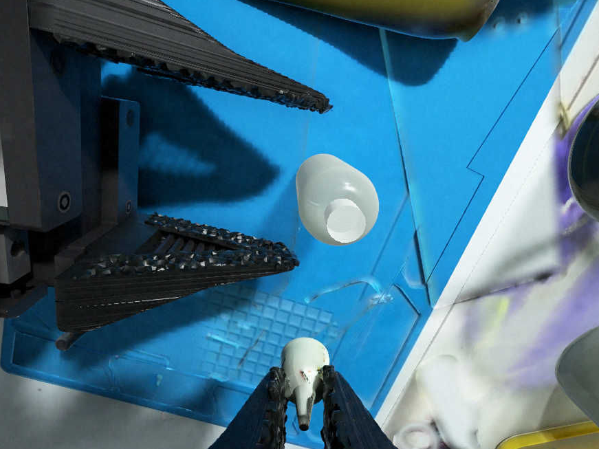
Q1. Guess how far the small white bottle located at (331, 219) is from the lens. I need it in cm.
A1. approximately 9.0 cm

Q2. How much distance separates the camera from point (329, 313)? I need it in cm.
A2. approximately 18.5 cm

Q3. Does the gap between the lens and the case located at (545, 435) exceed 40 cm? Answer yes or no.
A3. no

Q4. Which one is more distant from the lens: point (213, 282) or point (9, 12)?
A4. point (213, 282)

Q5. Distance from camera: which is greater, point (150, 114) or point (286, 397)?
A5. point (150, 114)

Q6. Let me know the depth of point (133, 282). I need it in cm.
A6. approximately 10.1 cm

